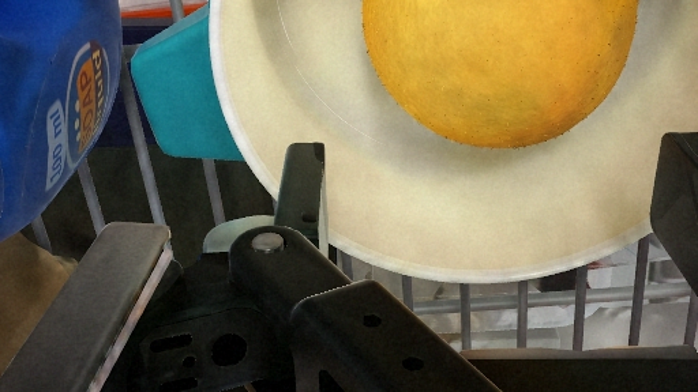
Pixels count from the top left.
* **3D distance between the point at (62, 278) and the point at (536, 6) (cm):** 18.4
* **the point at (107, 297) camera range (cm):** 10.2
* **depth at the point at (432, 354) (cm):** 9.1
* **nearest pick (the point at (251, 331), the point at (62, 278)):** point at (251, 331)
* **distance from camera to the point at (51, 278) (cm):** 26.8
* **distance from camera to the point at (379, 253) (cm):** 20.5
